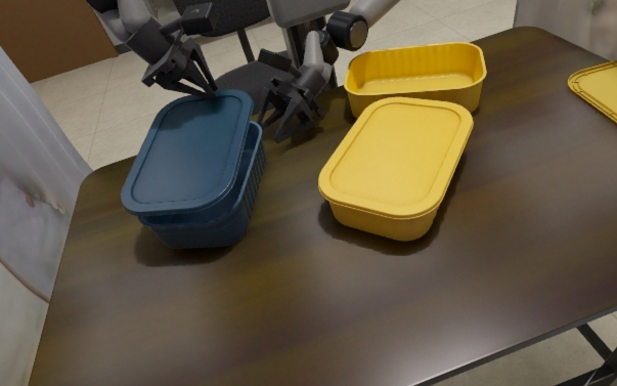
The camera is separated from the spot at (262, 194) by 64.8 centimeters.
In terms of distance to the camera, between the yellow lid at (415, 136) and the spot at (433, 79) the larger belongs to the spot at (433, 79).
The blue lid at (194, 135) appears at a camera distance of 59.9 centimeters.
